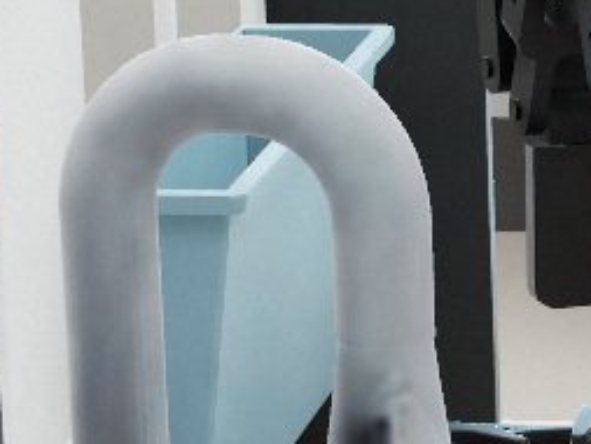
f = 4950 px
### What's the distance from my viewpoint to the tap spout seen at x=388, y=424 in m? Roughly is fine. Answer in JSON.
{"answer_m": 1.3}

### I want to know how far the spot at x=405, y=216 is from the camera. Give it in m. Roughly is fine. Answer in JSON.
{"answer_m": 1.3}

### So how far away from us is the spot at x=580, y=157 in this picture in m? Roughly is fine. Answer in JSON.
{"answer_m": 1.1}

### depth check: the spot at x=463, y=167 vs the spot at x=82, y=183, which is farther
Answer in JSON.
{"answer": "spot at x=463, y=167"}

